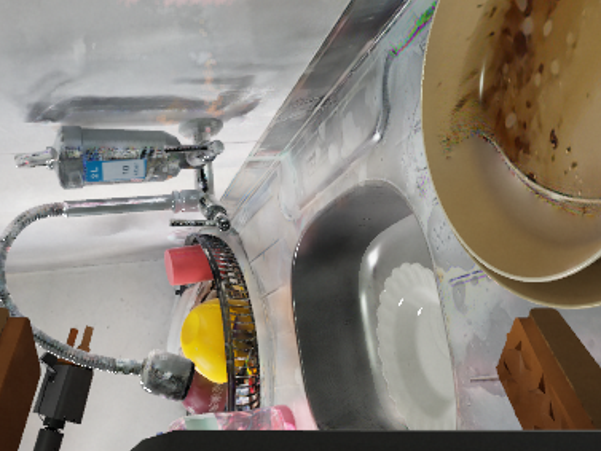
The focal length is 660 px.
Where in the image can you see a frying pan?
(533, 145)

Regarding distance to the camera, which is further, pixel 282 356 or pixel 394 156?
pixel 282 356

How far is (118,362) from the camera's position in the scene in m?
0.666

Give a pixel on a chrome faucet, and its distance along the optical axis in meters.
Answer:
(96, 163), 0.672 meters

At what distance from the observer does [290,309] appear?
0.972 meters

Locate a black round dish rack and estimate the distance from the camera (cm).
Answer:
[211,244], 119.1 cm

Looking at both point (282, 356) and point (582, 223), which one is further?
point (282, 356)

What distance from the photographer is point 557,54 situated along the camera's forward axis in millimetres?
420

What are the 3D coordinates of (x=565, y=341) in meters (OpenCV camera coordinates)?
(0.037, 0.017, 0.098)

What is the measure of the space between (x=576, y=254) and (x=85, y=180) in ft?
1.596

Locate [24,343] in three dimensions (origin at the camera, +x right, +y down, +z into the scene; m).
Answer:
(-0.040, 0.017, 0.092)

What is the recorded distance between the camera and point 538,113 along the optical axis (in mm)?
439

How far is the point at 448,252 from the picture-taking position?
0.563m

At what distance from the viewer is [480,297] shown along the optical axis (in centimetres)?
52.6

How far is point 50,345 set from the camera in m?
0.650

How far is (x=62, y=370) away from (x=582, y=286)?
2.897 feet

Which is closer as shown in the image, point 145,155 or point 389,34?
point 389,34

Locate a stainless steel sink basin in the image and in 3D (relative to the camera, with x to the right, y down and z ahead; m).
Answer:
(348, 384), at (0.067, 0.230, 0.951)

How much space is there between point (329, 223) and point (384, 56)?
29.1 centimetres

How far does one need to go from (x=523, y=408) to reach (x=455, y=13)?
41.7 cm

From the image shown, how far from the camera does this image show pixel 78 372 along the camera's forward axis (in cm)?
103.2
